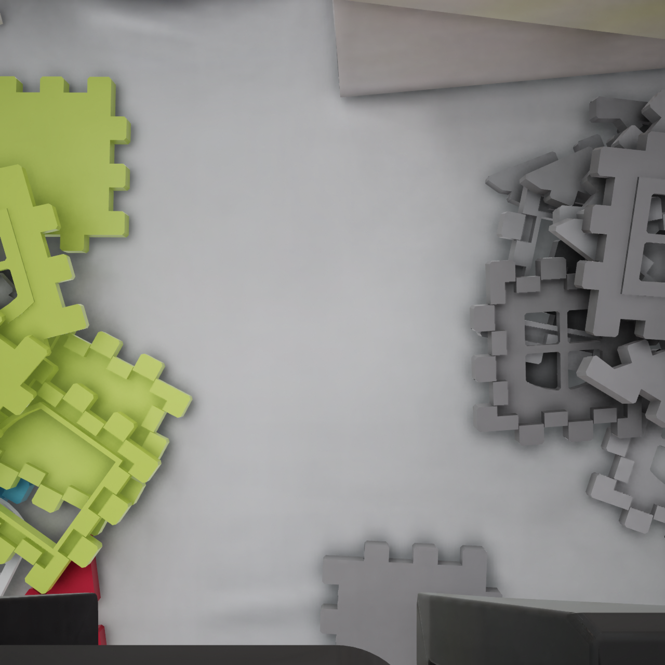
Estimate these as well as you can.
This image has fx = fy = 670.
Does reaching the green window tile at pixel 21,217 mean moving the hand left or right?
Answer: left
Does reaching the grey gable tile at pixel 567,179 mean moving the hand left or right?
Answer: right
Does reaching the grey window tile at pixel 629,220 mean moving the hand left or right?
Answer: right
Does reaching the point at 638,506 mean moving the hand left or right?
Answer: right
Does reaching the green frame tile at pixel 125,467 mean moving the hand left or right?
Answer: left
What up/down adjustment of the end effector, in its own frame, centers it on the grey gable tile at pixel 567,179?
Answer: up 3.7 inches
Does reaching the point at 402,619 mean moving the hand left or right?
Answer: right
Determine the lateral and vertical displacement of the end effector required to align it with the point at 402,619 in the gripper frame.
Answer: right 1.3 inches, then down 1.3 inches
